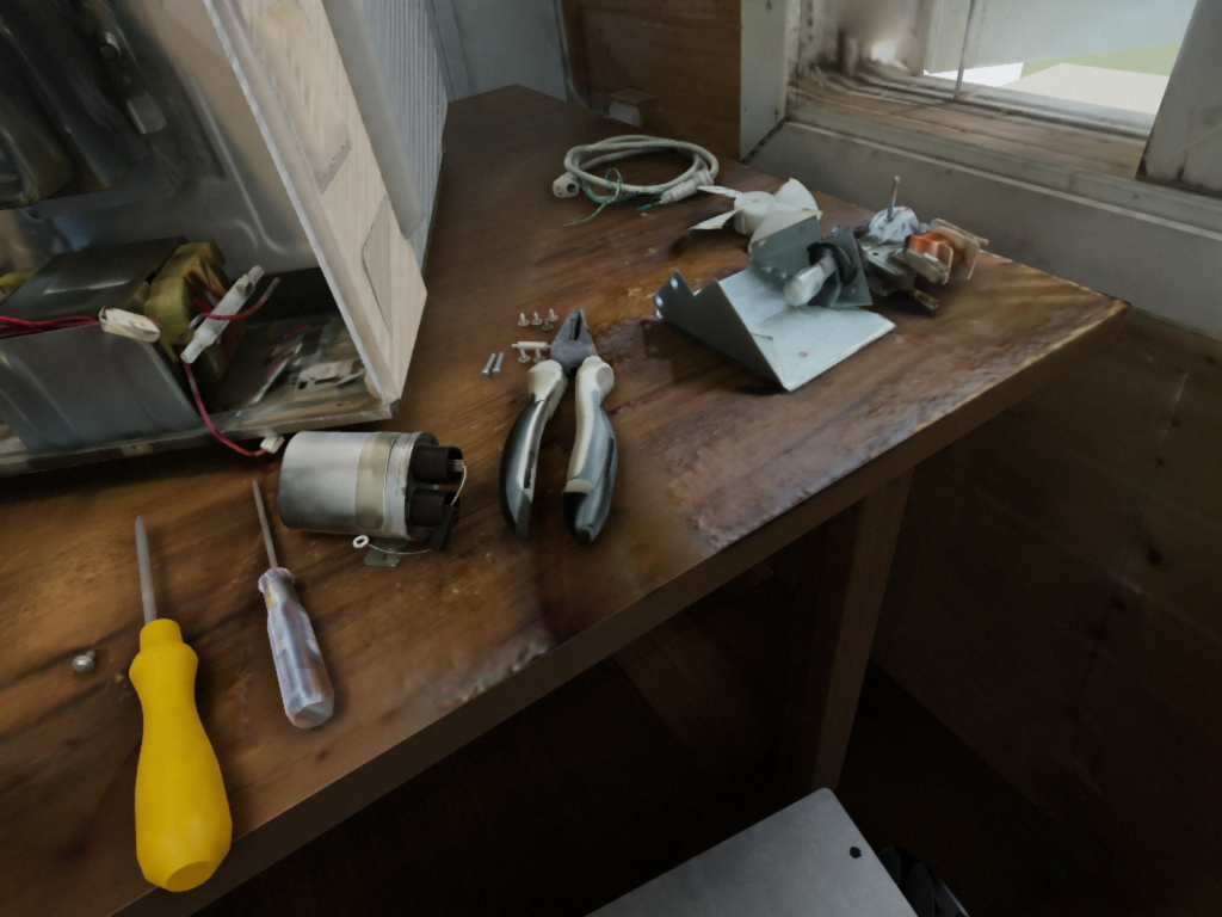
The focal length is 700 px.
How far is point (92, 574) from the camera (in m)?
0.37
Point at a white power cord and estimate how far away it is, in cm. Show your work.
Location: (636, 143)
Edges: (552, 189), (713, 155)
Size in the image = √((713 - 552)² + (189 - 155)²) = 165 px
True size ≈ 15.9 cm
Depth = focal length · true size / size in the image = 700 · 15.9 / 165 = 67.5 cm
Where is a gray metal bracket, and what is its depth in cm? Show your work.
Location: (802, 276)
Edges: (707, 342), (863, 271)
Size in the image = √((863 - 707)² + (342 - 271)²) = 171 px
True size ≈ 11.3 cm
Depth = focal length · true size / size in the image = 700 · 11.3 / 171 = 46.3 cm
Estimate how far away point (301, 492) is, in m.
0.35
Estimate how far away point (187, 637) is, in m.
0.33
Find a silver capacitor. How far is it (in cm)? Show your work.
Location: (327, 469)
Edges: (277, 498), (459, 500)
Size in the image = √((459 - 277)² + (500 - 498)²) = 182 px
True size ≈ 9.5 cm
Depth = focal length · true size / size in the image = 700 · 9.5 / 182 = 36.5 cm
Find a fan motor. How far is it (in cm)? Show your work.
Location: (903, 245)
Edges: (880, 295), (936, 218)
Size in the image = √((936 - 880)² + (295 - 218)²) = 95 px
True size ≈ 6.2 cm
Depth = focal length · true size / size in the image = 700 · 6.2 / 95 = 45.7 cm
